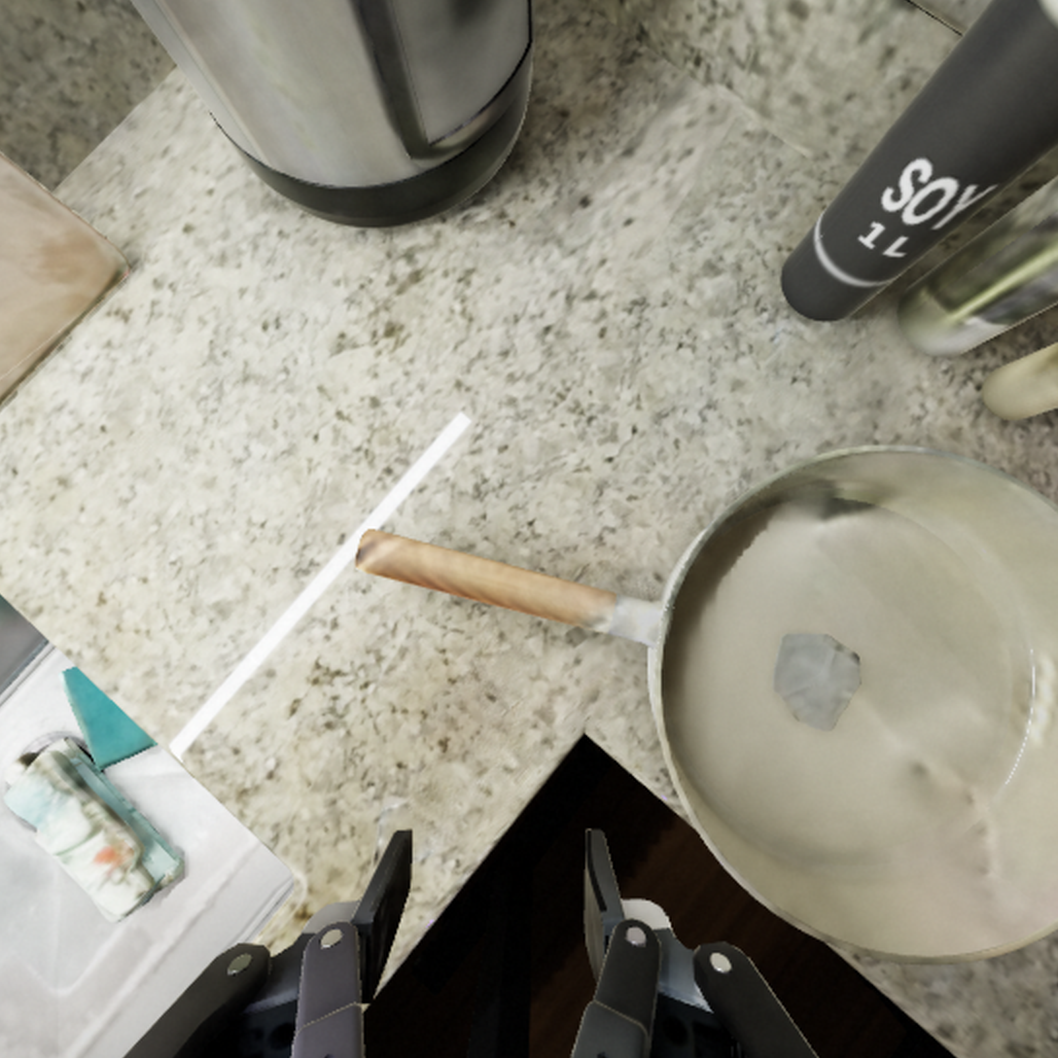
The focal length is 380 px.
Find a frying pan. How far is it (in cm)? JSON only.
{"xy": [996, 627], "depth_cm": 26.6}
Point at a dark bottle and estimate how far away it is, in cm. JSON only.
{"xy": [992, 117], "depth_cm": 16.6}
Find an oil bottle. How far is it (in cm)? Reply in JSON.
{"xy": [1041, 242], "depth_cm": 21.0}
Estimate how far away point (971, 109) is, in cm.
16.8
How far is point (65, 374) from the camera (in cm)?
29.3
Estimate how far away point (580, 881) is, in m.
1.07
